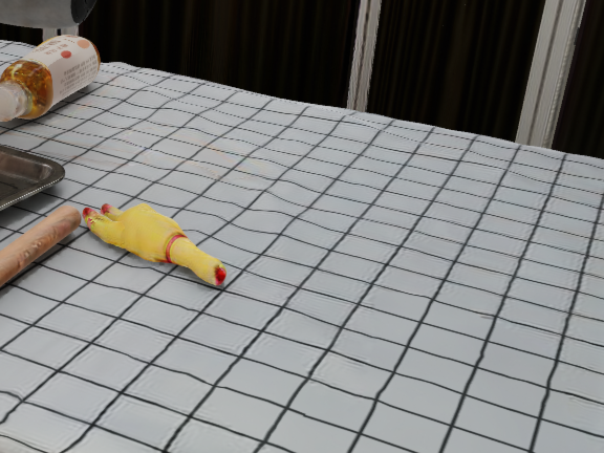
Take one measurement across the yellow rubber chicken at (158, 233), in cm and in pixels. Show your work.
Actual size ≈ 3.9 cm
Opposite edges: (147, 259), (166, 216)
Apparent size = √((166 - 147)² + (259 - 216)²) = 47 px
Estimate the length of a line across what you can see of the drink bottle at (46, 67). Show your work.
Actual size ≈ 6.1 cm
Opposite edges: (34, 49), (65, 96)
Apparent size = √((65 - 34)² + (96 - 49)²) = 56 px
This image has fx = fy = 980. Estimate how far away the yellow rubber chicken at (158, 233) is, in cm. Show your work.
Depth = focal length × actual size / apparent size = 980 × 3.9 / 47 = 81.3 cm
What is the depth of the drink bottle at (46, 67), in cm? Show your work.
Depth = focal length × actual size / apparent size = 980 × 6.1 / 56 = 106.8 cm
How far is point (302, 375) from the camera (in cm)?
64.3
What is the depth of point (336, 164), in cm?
99.3
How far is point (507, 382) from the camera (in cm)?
65.2
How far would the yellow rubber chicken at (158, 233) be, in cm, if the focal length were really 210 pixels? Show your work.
Depth = focal length × actual size / apparent size = 210 × 3.9 / 47 = 17.4 cm
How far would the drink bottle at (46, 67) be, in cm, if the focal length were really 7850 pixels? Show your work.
Depth = focal length × actual size / apparent size = 7850 × 6.1 / 56 = 855.1 cm
